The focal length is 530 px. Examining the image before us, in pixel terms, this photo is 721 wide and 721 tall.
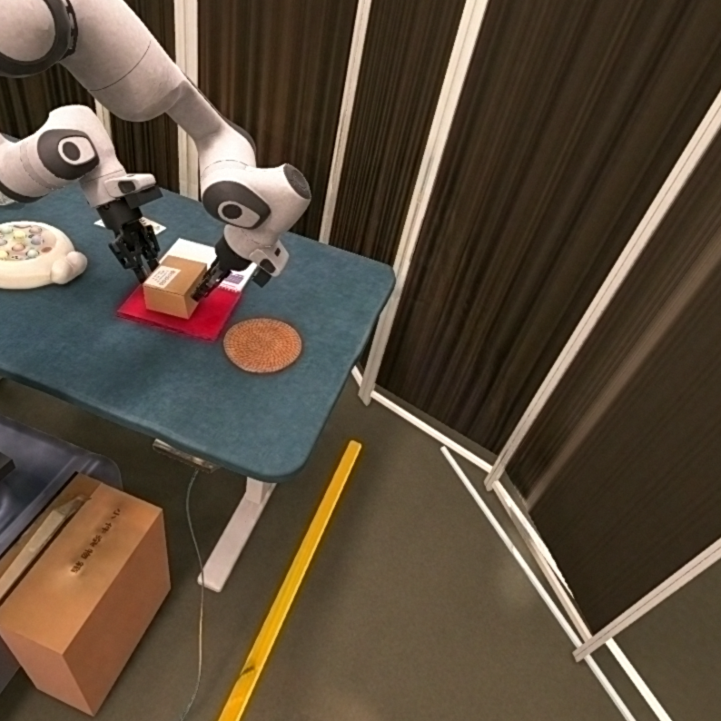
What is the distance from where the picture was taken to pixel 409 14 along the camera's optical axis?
1.342 metres

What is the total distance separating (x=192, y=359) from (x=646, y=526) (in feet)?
3.508

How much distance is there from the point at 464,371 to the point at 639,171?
750 mm

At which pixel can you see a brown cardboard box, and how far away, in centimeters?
[181, 278], 106.8 centimeters

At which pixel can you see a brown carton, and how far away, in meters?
(64,634), 0.958 meters

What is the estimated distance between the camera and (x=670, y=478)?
117.4 centimetres

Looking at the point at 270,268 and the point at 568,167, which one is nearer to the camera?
the point at 270,268

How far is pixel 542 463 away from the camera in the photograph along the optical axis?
1.571 metres

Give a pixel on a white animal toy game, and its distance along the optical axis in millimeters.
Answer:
[3, 254], 1062 millimeters

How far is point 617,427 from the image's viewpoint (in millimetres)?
1298

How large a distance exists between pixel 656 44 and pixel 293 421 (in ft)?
3.228

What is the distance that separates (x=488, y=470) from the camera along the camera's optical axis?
71.76 inches

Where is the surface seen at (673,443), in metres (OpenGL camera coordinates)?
(0.662, -0.173, -1.159)

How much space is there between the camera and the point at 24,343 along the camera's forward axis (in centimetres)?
98.2

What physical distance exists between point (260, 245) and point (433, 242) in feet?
2.223

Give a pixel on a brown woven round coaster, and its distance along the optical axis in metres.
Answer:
(254, 350), 1.075 metres

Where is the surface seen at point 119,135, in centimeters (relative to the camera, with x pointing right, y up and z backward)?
(-89.1, 83.1, -190.7)

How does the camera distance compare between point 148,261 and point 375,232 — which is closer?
point 148,261

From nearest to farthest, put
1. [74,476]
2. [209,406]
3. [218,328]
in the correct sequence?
[209,406] < [218,328] < [74,476]

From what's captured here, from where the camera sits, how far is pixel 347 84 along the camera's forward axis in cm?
166.4

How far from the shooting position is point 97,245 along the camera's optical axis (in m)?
1.227
